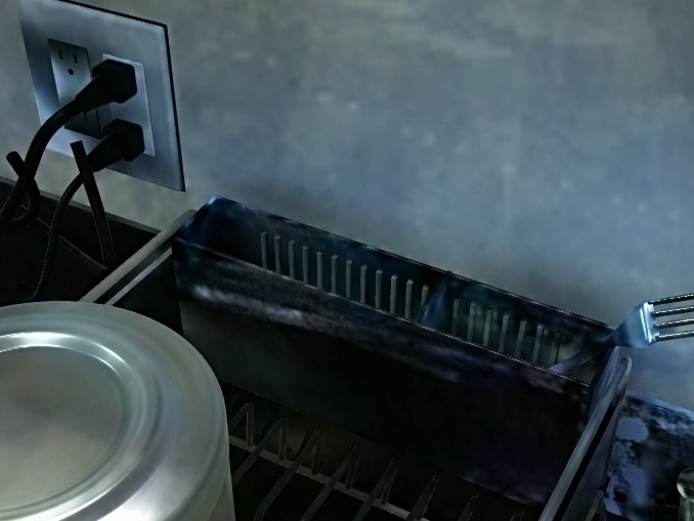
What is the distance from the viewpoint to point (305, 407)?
62.3cm

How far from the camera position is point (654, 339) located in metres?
0.50

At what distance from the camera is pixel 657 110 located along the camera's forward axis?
0.51 metres

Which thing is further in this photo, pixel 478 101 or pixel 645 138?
pixel 478 101

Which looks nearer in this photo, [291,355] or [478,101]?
[478,101]

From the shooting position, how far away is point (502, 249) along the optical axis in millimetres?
599

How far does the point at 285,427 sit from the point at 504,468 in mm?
125

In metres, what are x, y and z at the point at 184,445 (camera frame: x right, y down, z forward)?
(-0.063, 0.072, 0.388)

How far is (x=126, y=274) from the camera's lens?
1.927ft

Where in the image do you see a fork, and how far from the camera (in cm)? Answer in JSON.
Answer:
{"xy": [637, 323], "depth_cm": 50.8}

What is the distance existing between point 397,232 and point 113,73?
0.21 metres

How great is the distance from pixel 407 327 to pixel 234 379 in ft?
0.50

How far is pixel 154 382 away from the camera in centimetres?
41.0

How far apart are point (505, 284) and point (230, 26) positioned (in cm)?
22.6

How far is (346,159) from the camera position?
620mm

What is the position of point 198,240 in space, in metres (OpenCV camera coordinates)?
(-0.091, -0.012, 0.621)

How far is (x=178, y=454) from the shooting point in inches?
15.12

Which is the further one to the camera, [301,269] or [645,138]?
[301,269]
